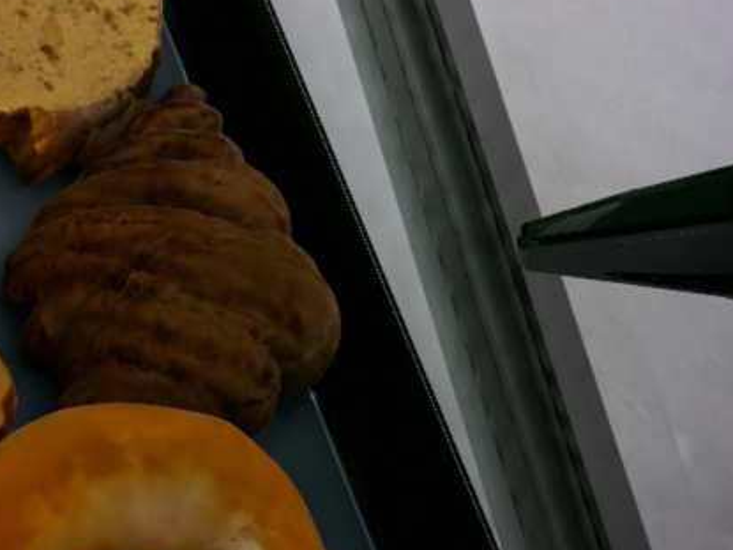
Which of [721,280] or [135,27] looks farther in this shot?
[135,27]

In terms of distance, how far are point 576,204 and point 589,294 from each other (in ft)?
0.096

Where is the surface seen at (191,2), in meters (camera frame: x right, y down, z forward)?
(-0.047, -0.073, 0.741)

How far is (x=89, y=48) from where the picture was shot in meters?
0.689

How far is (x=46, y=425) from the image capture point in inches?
23.85

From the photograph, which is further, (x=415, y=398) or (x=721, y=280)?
(x=415, y=398)

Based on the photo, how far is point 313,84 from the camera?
2.494 feet

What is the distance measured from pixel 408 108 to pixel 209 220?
150 millimetres

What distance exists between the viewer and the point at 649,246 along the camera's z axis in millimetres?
354

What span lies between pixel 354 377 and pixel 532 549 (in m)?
0.079

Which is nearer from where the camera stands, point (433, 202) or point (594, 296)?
point (594, 296)

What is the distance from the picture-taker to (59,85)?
679mm

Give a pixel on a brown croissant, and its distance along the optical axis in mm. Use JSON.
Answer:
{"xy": [154, 267], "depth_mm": 652}

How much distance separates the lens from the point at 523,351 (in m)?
0.761

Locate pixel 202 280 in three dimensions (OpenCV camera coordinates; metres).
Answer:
(-0.039, 0.001, 0.654)

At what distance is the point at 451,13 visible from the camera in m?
0.779

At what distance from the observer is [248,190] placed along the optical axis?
0.676m

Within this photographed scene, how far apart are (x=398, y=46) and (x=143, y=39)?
0.123 metres
